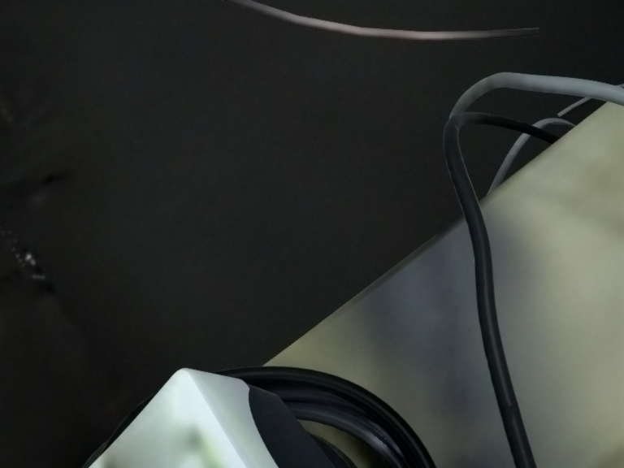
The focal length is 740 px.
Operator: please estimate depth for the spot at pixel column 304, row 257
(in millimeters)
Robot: Maybe 1109 mm.
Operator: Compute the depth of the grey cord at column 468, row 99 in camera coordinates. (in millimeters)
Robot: Depth: 317 mm.
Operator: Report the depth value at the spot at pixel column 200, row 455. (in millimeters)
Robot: The depth is 195 mm.
